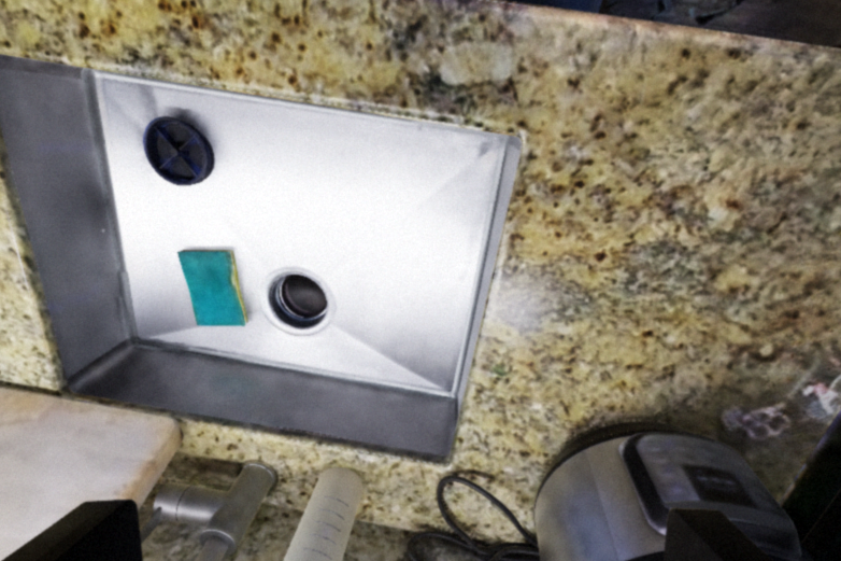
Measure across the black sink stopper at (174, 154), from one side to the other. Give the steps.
True size ≈ 7.9 cm
Opposite edges: (157, 172), (198, 130)
Apparent size = √((198 − 157)² + (172 − 130)²) = 59 px
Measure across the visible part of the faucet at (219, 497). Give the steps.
True size ≈ 7.8 cm
Opposite edges: (200, 486), (253, 517)
Apparent size = √((253 − 200)² + (517 − 486)²) = 61 px
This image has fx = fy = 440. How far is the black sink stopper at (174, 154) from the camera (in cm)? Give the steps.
Distance from the camera = focal length × true size / apparent size = 440 × 7.9 / 59 = 58.9 cm
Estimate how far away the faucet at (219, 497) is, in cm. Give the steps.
Distance from the camera = focal length × true size / apparent size = 440 × 7.8 / 61 = 56.3 cm
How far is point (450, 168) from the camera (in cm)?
55.7
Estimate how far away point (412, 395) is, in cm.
69.2
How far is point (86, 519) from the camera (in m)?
0.066
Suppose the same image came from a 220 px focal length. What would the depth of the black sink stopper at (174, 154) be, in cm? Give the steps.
Distance from the camera = focal length × true size / apparent size = 220 × 7.9 / 59 = 29.5 cm
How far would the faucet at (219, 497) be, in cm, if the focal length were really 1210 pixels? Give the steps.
Distance from the camera = focal length × true size / apparent size = 1210 × 7.8 / 61 = 154.7 cm
